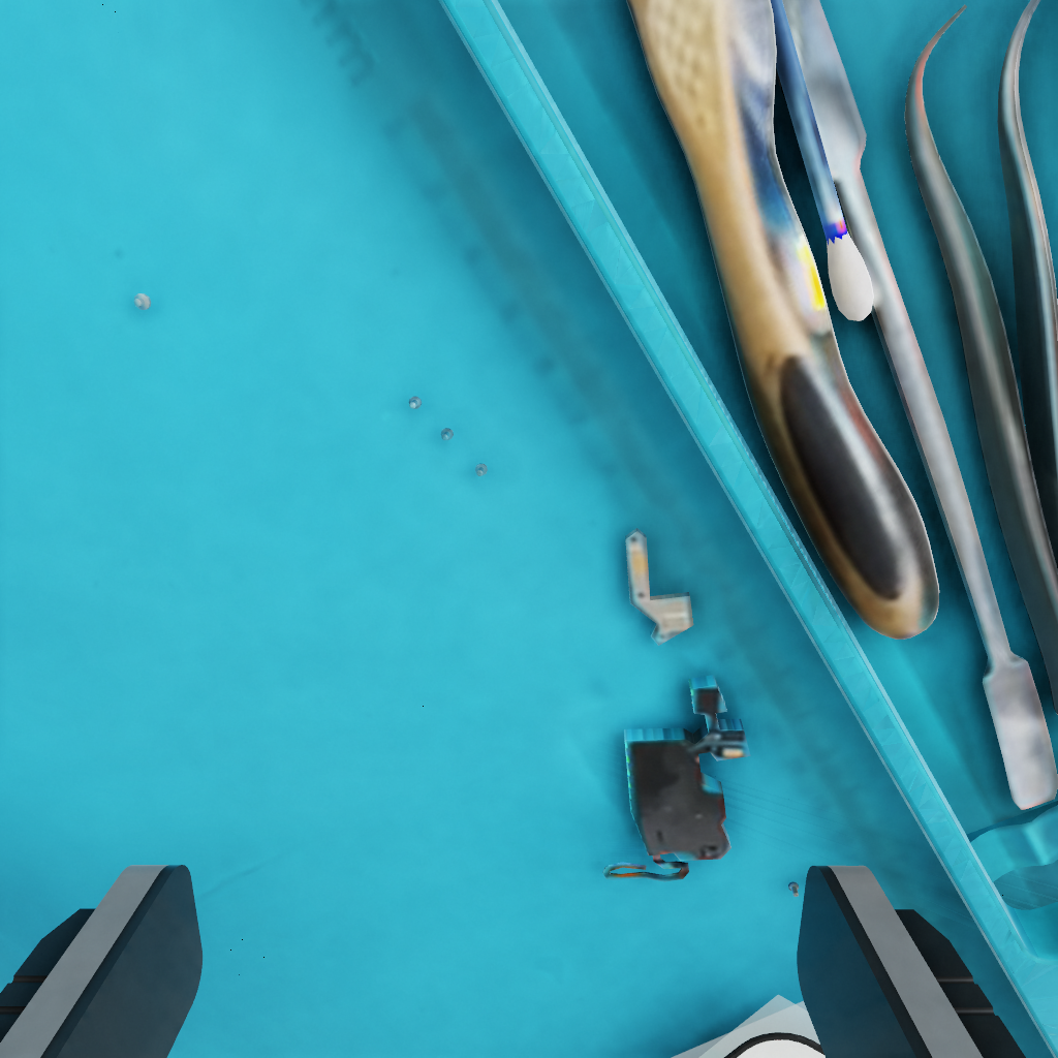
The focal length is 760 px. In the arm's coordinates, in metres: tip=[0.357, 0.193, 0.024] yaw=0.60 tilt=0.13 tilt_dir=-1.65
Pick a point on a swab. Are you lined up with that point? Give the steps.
Swab: at (852, 265)
Spot straight below the gripper: (523, 723)
Offset right in the image: about 0.047 m
Offset up in the image: about 0.086 m
Image right, in the arm's axes = (cos(yaw), sin(yaw)) = (cos(0.60), sin(0.60)) = (0.825, 0.565)
Image up, in the arm's axes = (-sin(yaw), cos(yaw)) = (-0.565, 0.825)
Move = offset right * image right + offset up * image up = 0.047 * (0.825, 0.565) + 0.086 * (-0.565, 0.825) = (-0.010, 0.098) m
New position = tip + move = (0.357, 0.193) + (-0.010, 0.098) = (0.347, 0.291) m
Length of the move = sqrt((-0.010)^2 + 0.098^2) = 0.099 m
Lined up (within 0.02 m)? 0.099 >= 0.02, so no
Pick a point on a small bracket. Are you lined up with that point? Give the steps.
Small bracket: at (670, 617)
Spot straight below the gripper: (523, 723)
Offset right in the image: about 0.025 m
Offset up in the image: about 0.026 m
Image right, in the arm's axes = (cos(yaw), sin(yaw)) = (cos(0.60), sin(0.60)) = (0.825, 0.565)
Image up, in the arm's axes = (-sin(yaw), cos(yaw)) = (-0.565, 0.825)
Move = offset right * image right + offset up * image up = 0.025 * (0.825, 0.565) + 0.026 * (-0.565, 0.825) = (0.006, 0.036) m
New position = tip + move = (0.357, 0.193) + (0.006, 0.036) = (0.363, 0.229) m
Length of the move = sqrt(0.006^2 + 0.036^2) = 0.036 m
Lined up (within 0.02 m)? 0.036 >= 0.02, so no
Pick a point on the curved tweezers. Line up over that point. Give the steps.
Curved tweezers: at (1020, 480)
Spot straight below the gripper: (523, 723)
Offset right in the image: about 0.078 m
Offset up in the image: about 0.053 m
Image right, in the arm's axes = (cos(yaw), sin(yaw)) = (cos(0.60), sin(0.60)) = (0.825, 0.565)
Image up, in the arm's axes = (-sin(yaw), cos(yaw)) = (-0.565, 0.825)
Move = offset right * image right + offset up * image up = 0.078 * (0.825, 0.565) + 0.053 * (-0.565, 0.825) = (0.034, 0.088) m
New position = tip + move = (0.357, 0.193) + (0.034, 0.088) = (0.391, 0.281) m
Length of the move = sqrt(0.034^2 + 0.088^2) = 0.094 m
Lined up to begin with (within 0.02 m)? 0.094 >= 0.02, so no
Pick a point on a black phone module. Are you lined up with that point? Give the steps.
Black phone module: at (686, 820)
Spot straight below the gripper: (523, 723)
Offset right in the image: about 0.032 m
Offset up in the image: about -0.017 m
Image right, in the arm's axes = (cos(yaw), sin(yaw)) = (cos(0.60), sin(0.60)) = (0.825, 0.565)
Image up, in the arm's axes = (-sin(yaw), cos(yaw)) = (-0.565, 0.825)
Move = offset right * image right + offset up * image up = 0.032 * (0.825, 0.565) + (-0.017) * (-0.565, 0.825) = (0.036, 0.004) m
New position = tip + move = (0.357, 0.193) + (0.036, 0.004) = (0.393, 0.197) m
Length of the move = sqrt(0.036^2 + 0.004^2) = 0.036 m
Lined up (within 0.02 m)? 0.036 >= 0.02, so no
